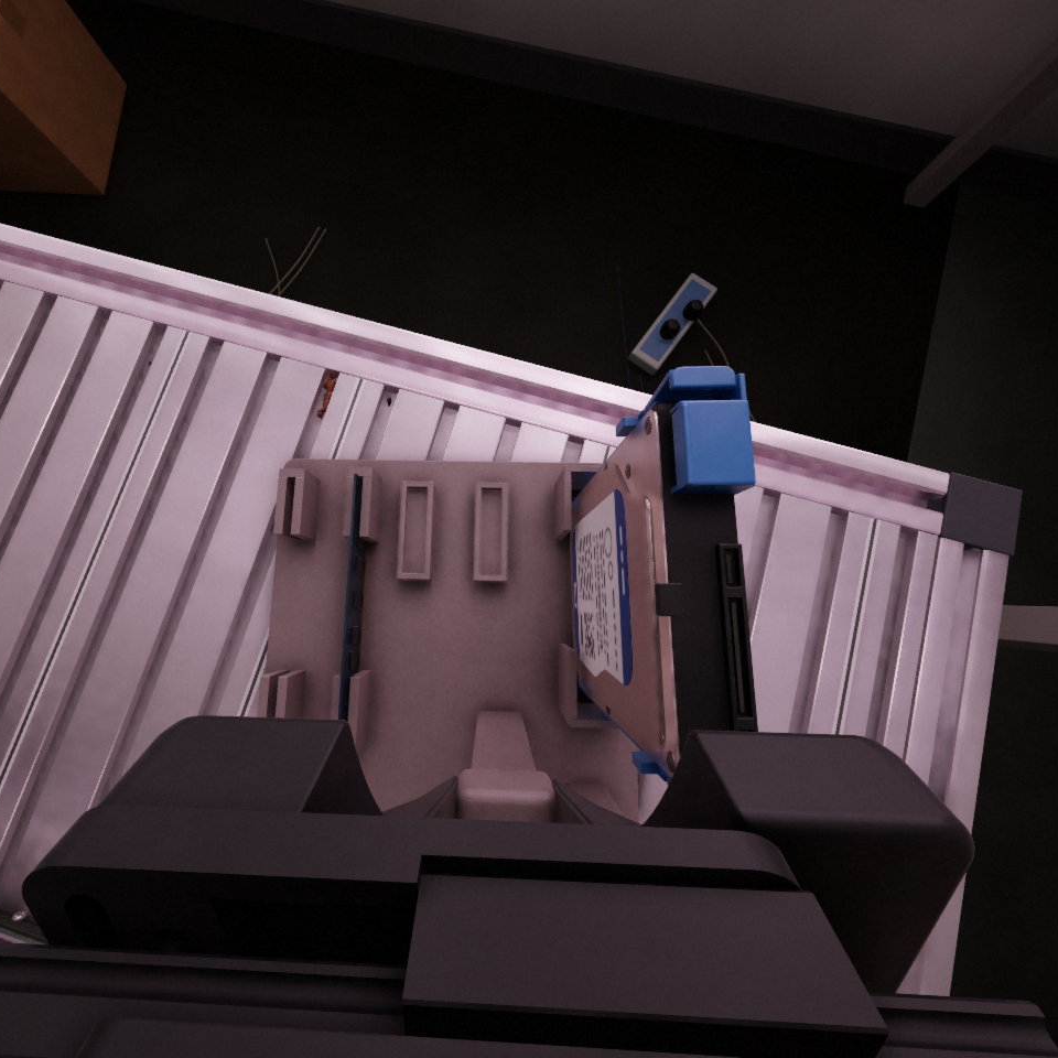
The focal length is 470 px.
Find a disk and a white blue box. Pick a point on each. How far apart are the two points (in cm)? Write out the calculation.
Disk: at (644, 667), depth ≈ 13.7 cm
White blue box: at (678, 311), depth ≈ 111.7 cm
Offset in the image plane ≈ 69.8 cm
Depth offset = 111.7 - 13.7 = 98.0 cm
Total distance = √(offset in the image plane² + depth offset²) = √(69.8² + 98.0²) = 120.3 cm
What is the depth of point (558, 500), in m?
0.26
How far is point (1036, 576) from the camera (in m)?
1.04
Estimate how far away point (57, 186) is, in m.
1.23
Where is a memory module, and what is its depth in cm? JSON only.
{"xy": [349, 652], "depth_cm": 24.6}
